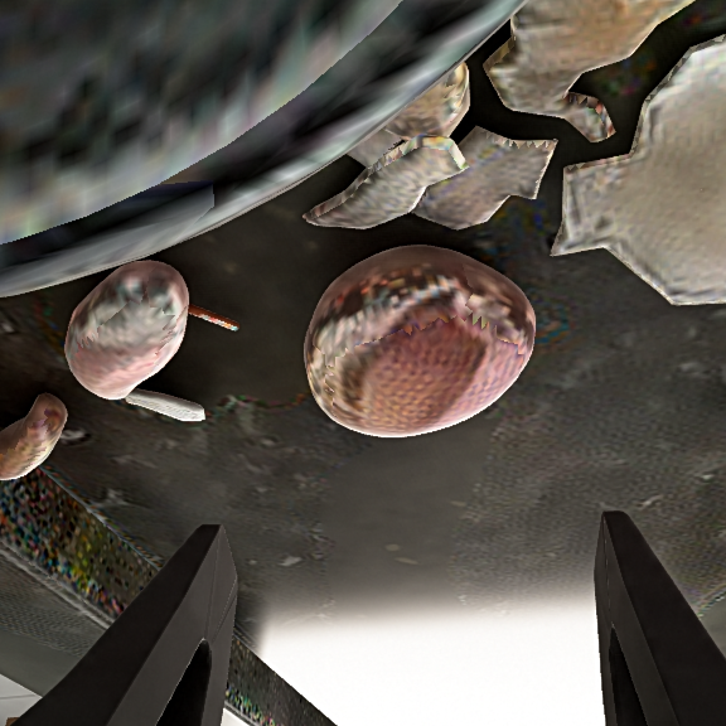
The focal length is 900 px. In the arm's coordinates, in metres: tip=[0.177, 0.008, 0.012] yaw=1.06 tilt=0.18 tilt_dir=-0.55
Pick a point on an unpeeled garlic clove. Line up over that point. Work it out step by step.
Unpeeled garlic clove: pixel (136, 335)
Where the gripper would land: (419, 424)
Offset right in the picture ≈ -0.045 m
Offset up in the picture ≈ 0.007 m
Picture right, in the arm's axes = (cos(yaw), sin(yaw)) = (cos(1.06), sin(1.06)) = (0.489, 0.872)
Picture up, in the arm's axes = (-sin(yaw), cos(yaw)) = (-0.872, 0.489)
Move = offset right × picture right + offset up × picture up = -0.045 × (0.489, 0.872) + 0.007 × (-0.872, 0.489) = (-0.028, -0.036) m
Goal = tip + move = (0.177, 0.008) + (-0.028, -0.036) = (0.149, -0.028) m
Distance to move = √((-0.028)² + (-0.036)²) = 0.046 m
Already lined up (within 0.02 m)? 0.046 ≥ 0.02, so no
